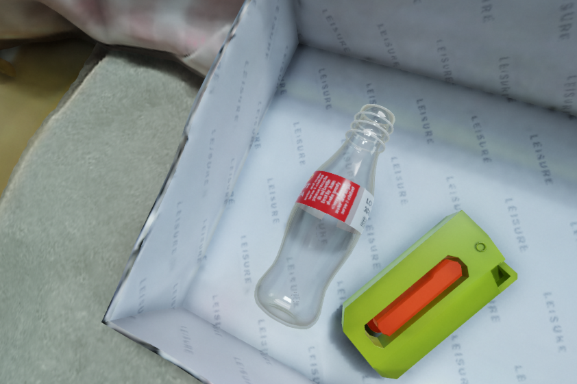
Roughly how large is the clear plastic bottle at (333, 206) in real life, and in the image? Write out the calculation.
Physical size ≈ 10.1 cm
Edge pixels: (276, 321), (383, 107)
Size in pixels = √((383 − 276)² + (321 − 107)²) = 239 px
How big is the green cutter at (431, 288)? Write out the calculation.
Physical size ≈ 7.0 cm
Edge pixels: (358, 350), (491, 239)
Size in pixels = √((491 − 358)² + (350 − 239)²) = 173 px
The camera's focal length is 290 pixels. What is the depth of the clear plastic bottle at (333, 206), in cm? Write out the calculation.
Distance = focal length × physical size ÷ size in pixels = 290 × 10.1 ÷ 239 = 12.3 cm
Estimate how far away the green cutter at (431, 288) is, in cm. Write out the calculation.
Distance = focal length × physical size ÷ size in pixels = 290 × 7.0 ÷ 173 = 11.7 cm
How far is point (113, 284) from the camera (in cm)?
16.3
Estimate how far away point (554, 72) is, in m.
0.123
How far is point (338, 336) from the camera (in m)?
0.139
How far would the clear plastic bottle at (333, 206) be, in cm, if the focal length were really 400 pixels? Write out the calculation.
Distance = focal length × physical size ÷ size in pixels = 400 × 10.1 ÷ 239 = 16.9 cm
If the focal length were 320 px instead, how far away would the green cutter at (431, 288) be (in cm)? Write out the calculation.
Distance = focal length × physical size ÷ size in pixels = 320 × 7.0 ÷ 173 = 12.9 cm
